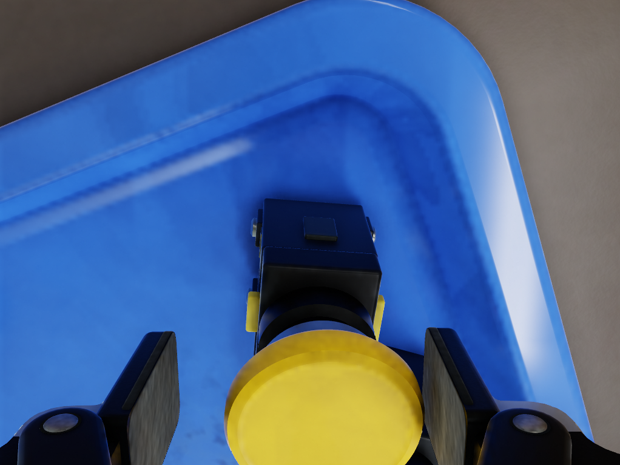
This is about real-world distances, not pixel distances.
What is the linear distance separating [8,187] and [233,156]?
0.059 meters

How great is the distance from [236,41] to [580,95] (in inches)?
3.95

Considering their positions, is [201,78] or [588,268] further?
[588,268]

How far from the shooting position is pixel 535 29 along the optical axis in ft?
0.557

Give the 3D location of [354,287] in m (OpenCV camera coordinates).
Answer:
(0.011, 0.013, 0.148)

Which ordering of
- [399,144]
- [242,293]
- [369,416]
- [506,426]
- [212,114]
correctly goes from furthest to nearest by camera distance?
1. [242,293]
2. [399,144]
3. [212,114]
4. [369,416]
5. [506,426]

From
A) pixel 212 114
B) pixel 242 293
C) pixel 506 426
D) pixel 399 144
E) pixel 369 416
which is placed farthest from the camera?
pixel 242 293

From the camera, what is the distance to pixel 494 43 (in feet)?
0.562

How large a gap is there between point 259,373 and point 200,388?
4.10 inches

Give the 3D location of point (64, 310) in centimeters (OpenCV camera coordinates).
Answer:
(-7.9, 2.5, 20.1)

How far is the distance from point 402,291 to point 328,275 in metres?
0.058

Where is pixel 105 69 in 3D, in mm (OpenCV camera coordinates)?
(-57, -45, 175)

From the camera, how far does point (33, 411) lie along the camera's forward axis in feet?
0.712

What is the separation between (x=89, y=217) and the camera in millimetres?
188

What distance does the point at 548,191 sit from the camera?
7.41 inches

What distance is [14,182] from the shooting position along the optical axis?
151mm

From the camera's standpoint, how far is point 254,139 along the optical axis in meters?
0.177

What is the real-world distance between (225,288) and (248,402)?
0.269 ft

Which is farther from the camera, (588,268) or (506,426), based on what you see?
(588,268)

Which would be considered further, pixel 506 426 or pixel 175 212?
pixel 175 212

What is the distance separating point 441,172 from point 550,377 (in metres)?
0.067

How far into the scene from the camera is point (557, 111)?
17.9cm

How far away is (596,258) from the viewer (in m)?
0.197
